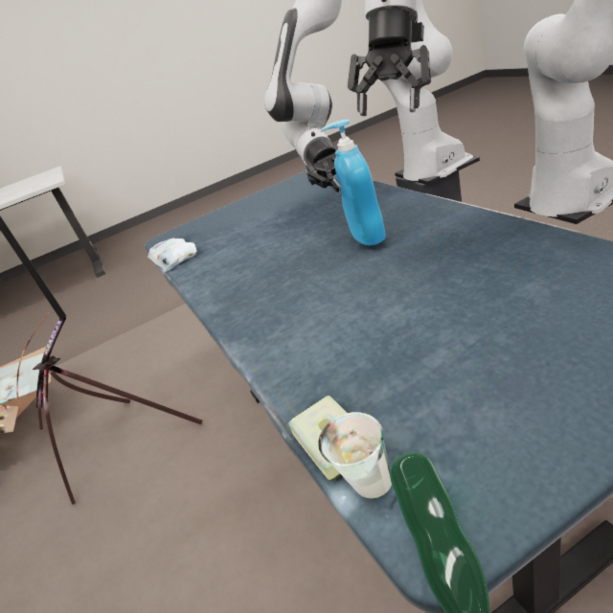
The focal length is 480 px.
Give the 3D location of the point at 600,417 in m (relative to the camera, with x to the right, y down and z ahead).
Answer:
(0.387, 0.146, 0.628)

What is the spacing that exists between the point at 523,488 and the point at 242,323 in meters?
0.664

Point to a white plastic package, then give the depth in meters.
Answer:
(171, 252), 1.458 meters

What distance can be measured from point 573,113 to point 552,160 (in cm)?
9.9

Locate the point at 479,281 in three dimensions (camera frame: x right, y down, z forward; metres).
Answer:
(0.347, -0.051, 0.957)

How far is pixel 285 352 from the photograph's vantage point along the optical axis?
3.061 ft

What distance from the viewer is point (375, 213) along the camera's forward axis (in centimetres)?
112.8

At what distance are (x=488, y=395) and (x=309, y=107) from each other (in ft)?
2.905

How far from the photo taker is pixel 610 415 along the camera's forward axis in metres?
0.626

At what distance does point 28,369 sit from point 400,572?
2089 millimetres

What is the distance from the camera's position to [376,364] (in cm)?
83.3

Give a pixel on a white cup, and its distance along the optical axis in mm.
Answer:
(361, 444), 653 mm

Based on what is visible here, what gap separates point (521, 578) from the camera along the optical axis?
102.5 cm

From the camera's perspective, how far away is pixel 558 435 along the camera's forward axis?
0.622m

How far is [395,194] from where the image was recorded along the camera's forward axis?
1.447 meters

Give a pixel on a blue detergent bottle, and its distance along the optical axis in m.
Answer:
(353, 180), 1.079 m

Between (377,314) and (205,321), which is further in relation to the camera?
(205,321)

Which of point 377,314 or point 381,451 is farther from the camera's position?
point 377,314

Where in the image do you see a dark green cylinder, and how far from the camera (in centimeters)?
[446, 554], 48.0 centimeters

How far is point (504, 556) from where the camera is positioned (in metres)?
0.518

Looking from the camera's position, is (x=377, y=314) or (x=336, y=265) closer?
(x=377, y=314)
